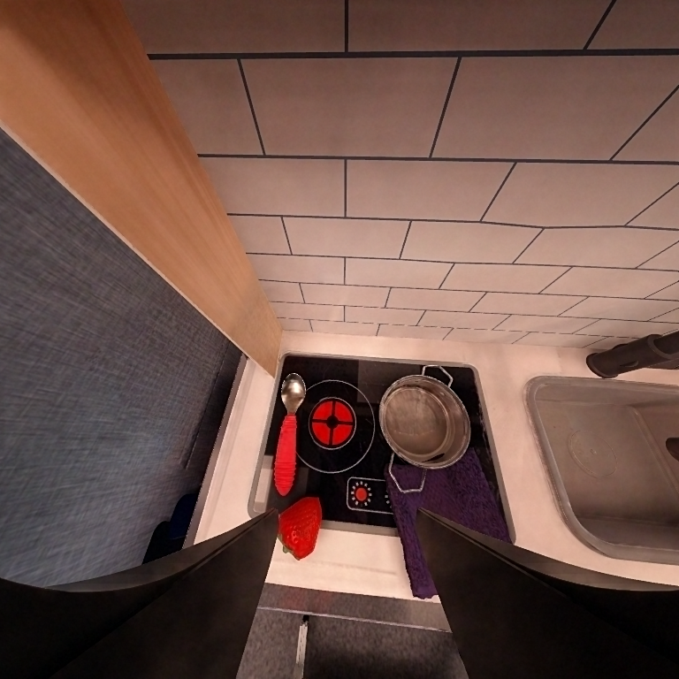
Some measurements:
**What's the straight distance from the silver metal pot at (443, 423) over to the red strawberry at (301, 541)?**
19.3 cm.

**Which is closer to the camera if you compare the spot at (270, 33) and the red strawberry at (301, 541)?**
The spot at (270, 33).

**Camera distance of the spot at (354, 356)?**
30.3 cm.

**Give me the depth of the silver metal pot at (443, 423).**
25.9 cm.

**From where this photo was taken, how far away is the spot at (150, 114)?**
10.1 cm.

